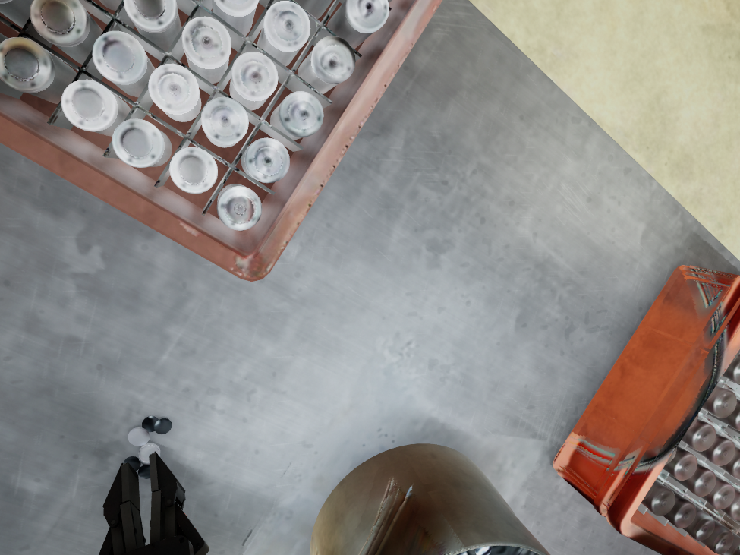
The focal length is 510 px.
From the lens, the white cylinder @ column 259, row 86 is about 376 mm away.
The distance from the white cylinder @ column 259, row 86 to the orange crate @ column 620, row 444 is 536 mm.
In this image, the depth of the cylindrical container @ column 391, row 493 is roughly 502 mm.
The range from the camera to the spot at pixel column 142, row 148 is 360 mm.
